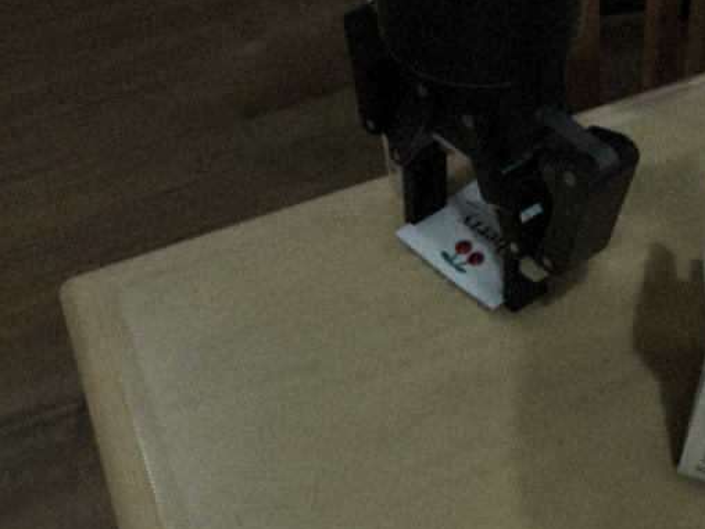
does the camera sit more than 20 cm from the spot at pixel (537, 242)
Reply YES or NO.
Answer:
YES.
Checking: how far is the spot at pixel (218, 208) from my camera right now?
Answer:
159.8 cm.
What's the range from the camera to the spot at pixel (210, 131)?
Answer:
173.7 cm.
Find the depth of the spot at pixel (246, 222).
Answer:
48.6 cm.
Checking: how far is the spot at pixel (246, 222) from the spot at pixel (537, 242)?
Answer:
16.0 cm.
Give me the range from the camera to the spot at pixel (594, 25).
Answer:
56.3 cm.
